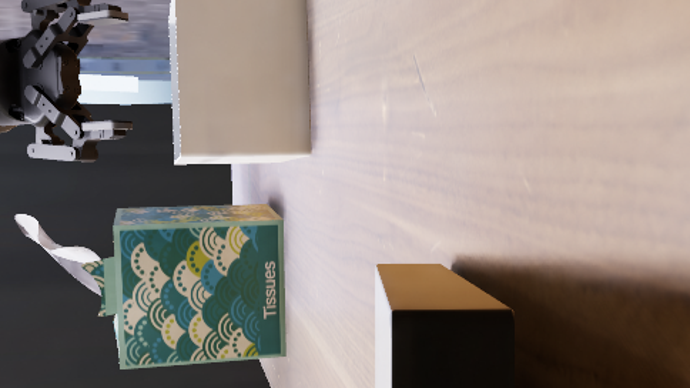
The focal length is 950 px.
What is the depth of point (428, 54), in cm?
35.2
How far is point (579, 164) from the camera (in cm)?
23.2
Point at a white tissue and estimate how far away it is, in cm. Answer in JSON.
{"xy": [30, 224], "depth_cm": 73.8}
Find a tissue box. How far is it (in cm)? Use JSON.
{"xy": [150, 284], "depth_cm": 72.3}
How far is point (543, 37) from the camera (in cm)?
25.0
